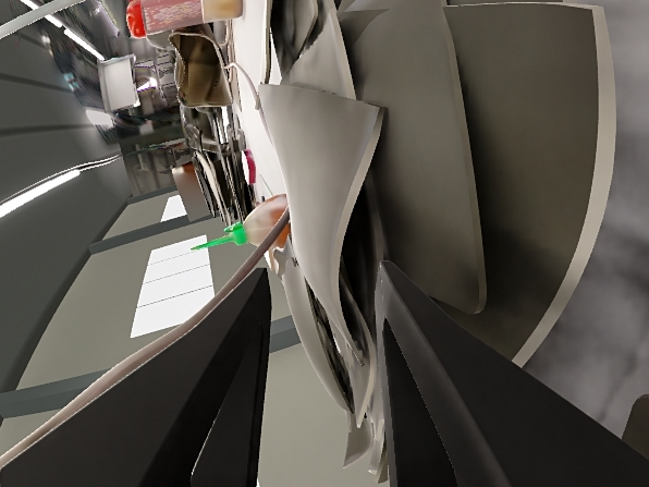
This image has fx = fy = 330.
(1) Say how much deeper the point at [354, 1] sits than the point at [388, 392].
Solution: 1.7 inches
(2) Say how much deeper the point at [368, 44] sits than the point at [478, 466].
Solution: 3.1 inches
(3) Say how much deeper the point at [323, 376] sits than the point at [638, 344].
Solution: 7.4 inches
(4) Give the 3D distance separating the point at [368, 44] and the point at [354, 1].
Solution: 1.2 inches
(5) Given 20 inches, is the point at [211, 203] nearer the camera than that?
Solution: no
